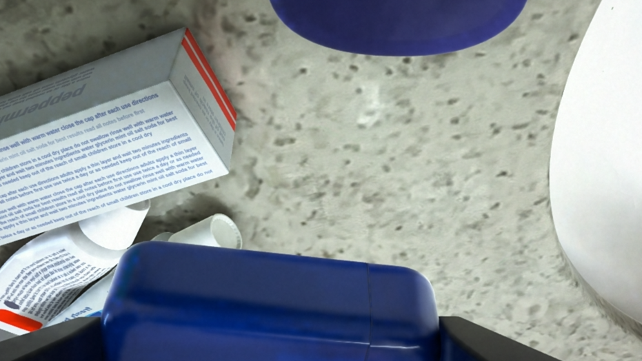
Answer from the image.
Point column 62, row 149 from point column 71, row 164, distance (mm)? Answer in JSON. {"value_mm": 6}
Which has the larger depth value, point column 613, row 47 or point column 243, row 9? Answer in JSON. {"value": "point column 613, row 47"}
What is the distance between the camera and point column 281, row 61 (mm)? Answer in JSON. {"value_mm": 210}
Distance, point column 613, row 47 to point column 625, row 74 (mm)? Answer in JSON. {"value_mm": 23}
